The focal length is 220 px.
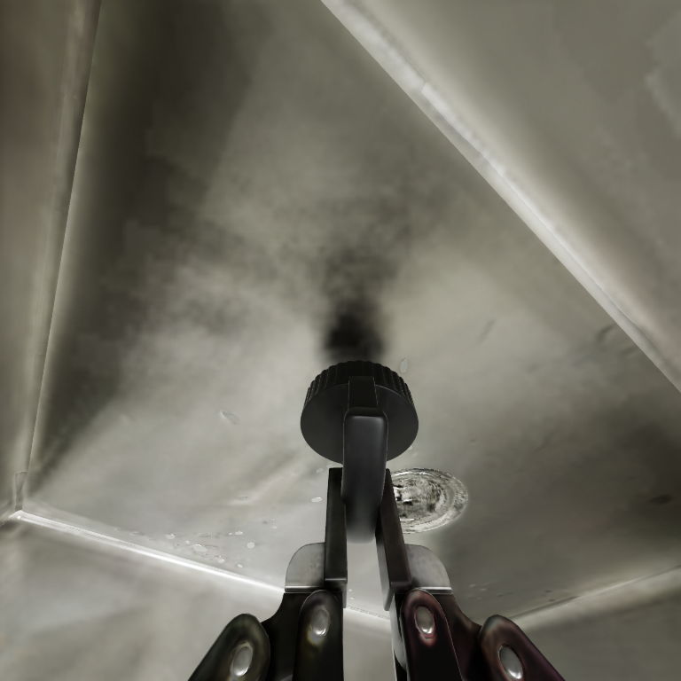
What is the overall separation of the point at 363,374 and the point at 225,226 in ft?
0.382

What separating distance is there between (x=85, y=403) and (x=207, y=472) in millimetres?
123

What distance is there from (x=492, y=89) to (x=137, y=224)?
0.596ft

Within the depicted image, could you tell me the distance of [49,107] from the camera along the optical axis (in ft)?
0.333

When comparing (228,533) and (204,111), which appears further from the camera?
(228,533)

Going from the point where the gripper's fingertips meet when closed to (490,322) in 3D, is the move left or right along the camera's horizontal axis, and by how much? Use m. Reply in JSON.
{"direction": "right", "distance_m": 0.096}

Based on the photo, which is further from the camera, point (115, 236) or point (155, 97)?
point (115, 236)

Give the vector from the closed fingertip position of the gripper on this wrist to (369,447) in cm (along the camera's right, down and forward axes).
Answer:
(0.2, -2.8, -2.7)

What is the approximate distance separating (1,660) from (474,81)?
1.789 ft

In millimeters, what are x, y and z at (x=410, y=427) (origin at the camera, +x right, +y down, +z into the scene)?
(39, 49, 125)

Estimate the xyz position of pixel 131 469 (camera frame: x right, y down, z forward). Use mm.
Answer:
(-215, 133, 231)

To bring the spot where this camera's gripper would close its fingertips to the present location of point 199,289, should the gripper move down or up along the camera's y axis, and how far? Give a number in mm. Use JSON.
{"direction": "up", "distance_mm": 98}

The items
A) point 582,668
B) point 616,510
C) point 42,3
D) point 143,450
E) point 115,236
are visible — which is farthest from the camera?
point 582,668

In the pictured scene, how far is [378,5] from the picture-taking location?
0.085m

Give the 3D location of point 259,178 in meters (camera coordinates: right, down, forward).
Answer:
(-0.043, -0.086, 0.120)

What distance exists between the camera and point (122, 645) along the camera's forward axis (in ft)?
0.797

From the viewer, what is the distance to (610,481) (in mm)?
237

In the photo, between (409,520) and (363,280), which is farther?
(409,520)

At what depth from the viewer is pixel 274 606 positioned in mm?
332

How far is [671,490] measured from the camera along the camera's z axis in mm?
238

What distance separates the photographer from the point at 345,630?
36.0 centimetres

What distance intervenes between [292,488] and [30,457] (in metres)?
0.255

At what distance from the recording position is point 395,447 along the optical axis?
13.3 cm

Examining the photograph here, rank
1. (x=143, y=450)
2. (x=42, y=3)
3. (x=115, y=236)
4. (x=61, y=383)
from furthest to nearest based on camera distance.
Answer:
(x=143, y=450) > (x=61, y=383) > (x=115, y=236) > (x=42, y=3)

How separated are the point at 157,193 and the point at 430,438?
274 millimetres

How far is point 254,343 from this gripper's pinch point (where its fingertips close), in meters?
0.115

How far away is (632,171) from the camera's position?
0.251 ft
